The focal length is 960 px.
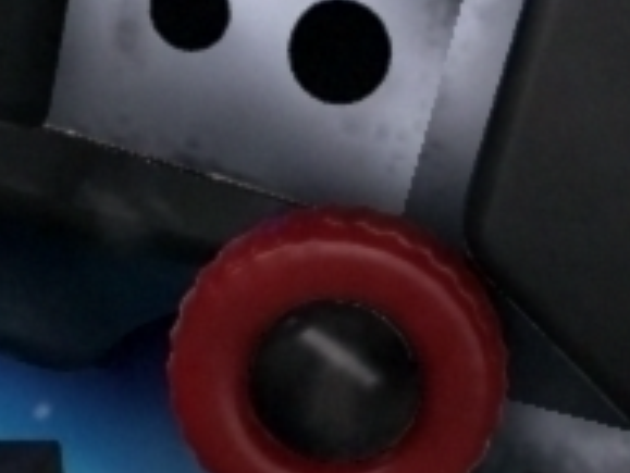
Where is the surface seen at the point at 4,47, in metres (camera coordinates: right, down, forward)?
(-0.032, -0.019, 0.104)

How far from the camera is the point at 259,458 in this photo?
11.2cm

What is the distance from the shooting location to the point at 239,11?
0.360 feet

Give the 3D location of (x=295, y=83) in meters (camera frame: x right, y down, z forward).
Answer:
(-0.002, -0.017, 0.112)

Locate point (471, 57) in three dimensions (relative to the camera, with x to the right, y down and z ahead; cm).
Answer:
(1.8, -2.0, 11.0)

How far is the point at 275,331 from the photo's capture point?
0.359 feet

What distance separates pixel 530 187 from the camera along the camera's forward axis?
10.6 cm

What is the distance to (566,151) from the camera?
10.5cm

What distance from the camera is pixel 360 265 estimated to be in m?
0.105

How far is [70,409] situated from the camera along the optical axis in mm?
247

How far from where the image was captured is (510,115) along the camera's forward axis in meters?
0.105

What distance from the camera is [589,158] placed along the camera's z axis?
4.11 inches
